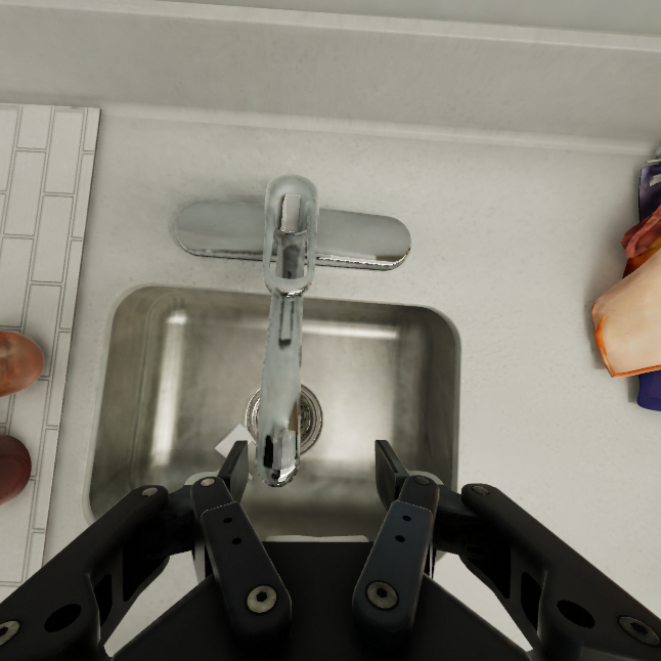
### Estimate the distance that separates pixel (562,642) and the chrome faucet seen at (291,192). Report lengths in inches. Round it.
10

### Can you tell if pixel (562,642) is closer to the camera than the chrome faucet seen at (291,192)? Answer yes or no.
yes

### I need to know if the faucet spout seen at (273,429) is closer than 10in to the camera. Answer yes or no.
yes

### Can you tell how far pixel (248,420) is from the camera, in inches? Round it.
18

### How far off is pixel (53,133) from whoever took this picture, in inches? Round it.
13

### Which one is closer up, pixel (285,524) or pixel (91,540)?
pixel (91,540)

